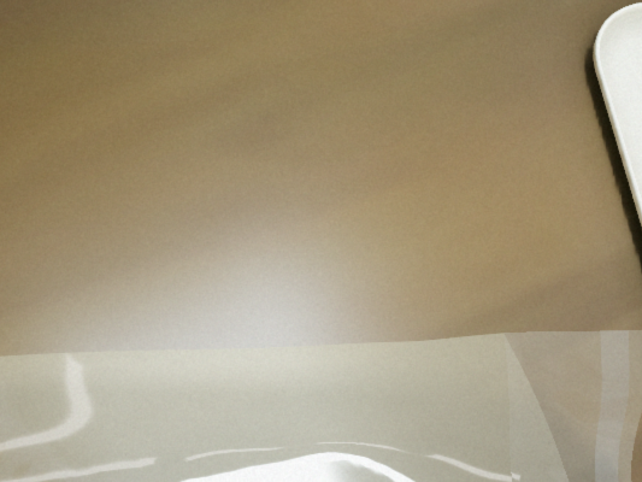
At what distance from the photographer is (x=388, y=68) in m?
0.361

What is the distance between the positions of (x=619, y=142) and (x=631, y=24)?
69 mm

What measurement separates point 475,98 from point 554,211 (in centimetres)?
6.0

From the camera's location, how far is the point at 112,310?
303 millimetres

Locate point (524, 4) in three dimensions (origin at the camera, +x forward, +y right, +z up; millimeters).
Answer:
(384, 93, 109)

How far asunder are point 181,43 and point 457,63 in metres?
0.120

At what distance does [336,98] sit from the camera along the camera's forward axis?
35.1 centimetres

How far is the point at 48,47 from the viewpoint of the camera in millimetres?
344

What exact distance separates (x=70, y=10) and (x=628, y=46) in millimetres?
247

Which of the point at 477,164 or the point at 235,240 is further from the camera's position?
the point at 477,164

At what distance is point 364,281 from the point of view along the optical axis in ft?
1.048

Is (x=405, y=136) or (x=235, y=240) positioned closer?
(x=235, y=240)

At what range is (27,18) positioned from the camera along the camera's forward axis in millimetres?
348

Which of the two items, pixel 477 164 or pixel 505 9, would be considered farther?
pixel 505 9

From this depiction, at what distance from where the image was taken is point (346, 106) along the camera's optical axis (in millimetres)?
350

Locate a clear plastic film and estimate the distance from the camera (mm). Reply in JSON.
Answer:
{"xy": [614, 374], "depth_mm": 260}

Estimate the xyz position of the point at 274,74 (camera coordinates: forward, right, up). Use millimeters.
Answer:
(352, -20, 71)

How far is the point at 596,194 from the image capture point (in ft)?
1.141
